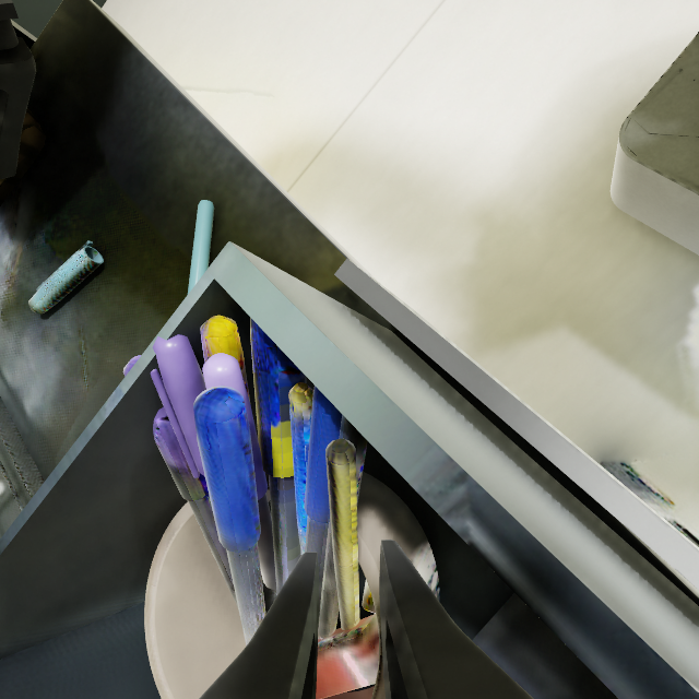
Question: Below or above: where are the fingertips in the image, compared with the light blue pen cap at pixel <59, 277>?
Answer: below

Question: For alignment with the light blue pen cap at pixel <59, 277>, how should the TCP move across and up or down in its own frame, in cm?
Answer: 15.1 centimeters to the left, then 2.0 centimeters up

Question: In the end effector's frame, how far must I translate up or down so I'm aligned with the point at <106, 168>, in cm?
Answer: 7.3 centimeters up

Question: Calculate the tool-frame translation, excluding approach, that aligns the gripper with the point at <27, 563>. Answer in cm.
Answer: 8.3 centimeters to the left, then 1.7 centimeters down

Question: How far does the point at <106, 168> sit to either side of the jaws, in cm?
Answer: 13.3 centimeters to the left

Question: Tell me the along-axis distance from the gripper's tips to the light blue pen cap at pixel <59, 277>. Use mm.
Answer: 182 millimeters

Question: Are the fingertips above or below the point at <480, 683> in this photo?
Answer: above

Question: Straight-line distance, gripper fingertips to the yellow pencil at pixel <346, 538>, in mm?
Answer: 10 millimeters

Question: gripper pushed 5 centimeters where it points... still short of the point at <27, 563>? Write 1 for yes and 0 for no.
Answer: 0

